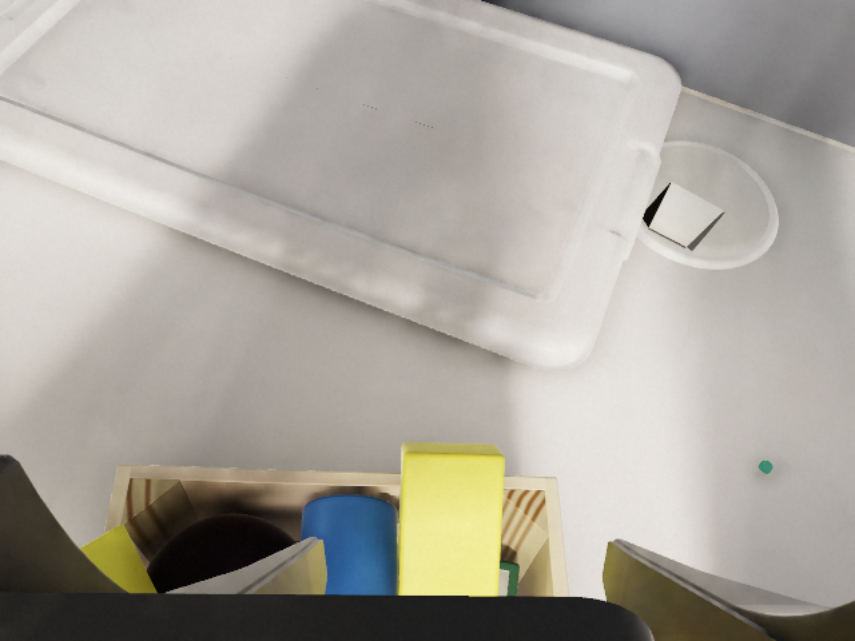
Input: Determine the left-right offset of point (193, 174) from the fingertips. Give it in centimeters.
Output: left: 11.7 cm
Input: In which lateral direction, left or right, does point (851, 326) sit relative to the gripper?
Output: right
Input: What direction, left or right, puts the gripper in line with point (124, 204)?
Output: left
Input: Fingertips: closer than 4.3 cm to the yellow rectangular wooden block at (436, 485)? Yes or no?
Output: no
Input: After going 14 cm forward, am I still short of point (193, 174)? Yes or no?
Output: yes
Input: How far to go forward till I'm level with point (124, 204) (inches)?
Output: 8.6 in
